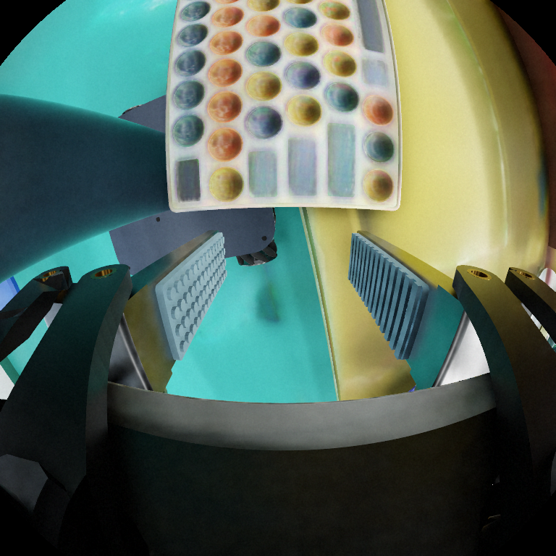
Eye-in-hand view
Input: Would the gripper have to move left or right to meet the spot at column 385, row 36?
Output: right
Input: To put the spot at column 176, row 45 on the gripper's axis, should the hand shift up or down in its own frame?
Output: up
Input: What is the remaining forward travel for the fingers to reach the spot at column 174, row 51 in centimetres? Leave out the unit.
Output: 0.6
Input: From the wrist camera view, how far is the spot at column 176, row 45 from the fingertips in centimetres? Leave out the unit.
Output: 12.7
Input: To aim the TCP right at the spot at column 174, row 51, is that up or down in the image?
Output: up
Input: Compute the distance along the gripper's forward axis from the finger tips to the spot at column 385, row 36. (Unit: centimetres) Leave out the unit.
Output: 0.7
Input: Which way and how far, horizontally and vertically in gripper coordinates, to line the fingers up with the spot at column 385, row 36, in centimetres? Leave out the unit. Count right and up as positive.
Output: 5.1, 12.1
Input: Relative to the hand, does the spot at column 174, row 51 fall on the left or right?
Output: left
